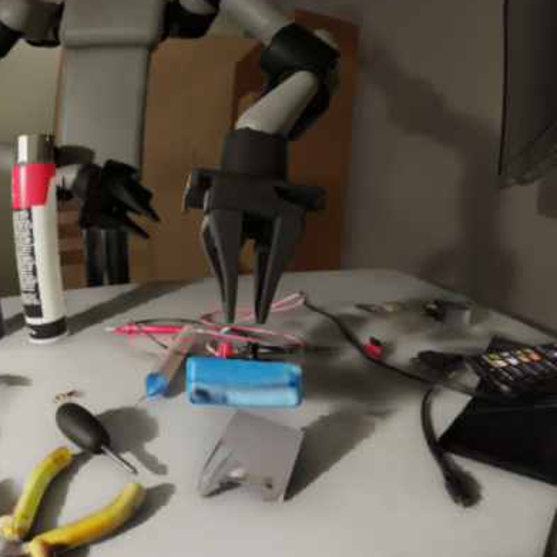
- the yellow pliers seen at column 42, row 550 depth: 121mm
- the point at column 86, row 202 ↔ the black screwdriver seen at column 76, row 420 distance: 338mm
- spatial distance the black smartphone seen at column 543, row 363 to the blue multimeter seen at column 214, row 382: 340mm
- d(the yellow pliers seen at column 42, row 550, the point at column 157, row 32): 741mm
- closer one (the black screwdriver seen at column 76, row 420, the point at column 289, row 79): the black screwdriver seen at column 76, row 420
